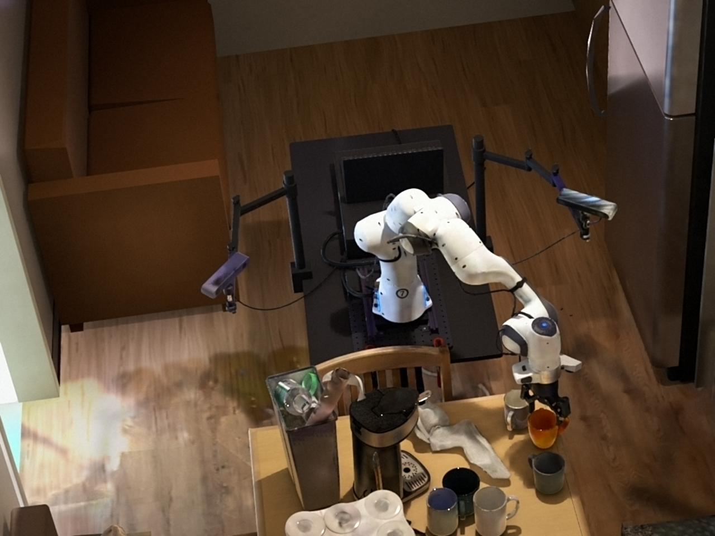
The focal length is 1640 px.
Give me the depth of the cardboard tube @ [323, 406]. about 4.38 m
depth of pixel [672, 352] about 5.82 m
Estimate the camera's range to the gray mug @ [550, 477]. about 4.56 m
